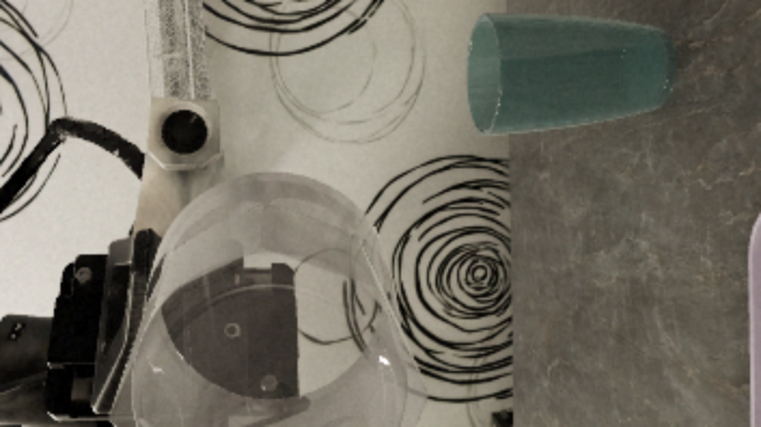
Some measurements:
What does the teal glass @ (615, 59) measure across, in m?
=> 0.070 m.
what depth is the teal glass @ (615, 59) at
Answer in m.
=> 0.392 m.
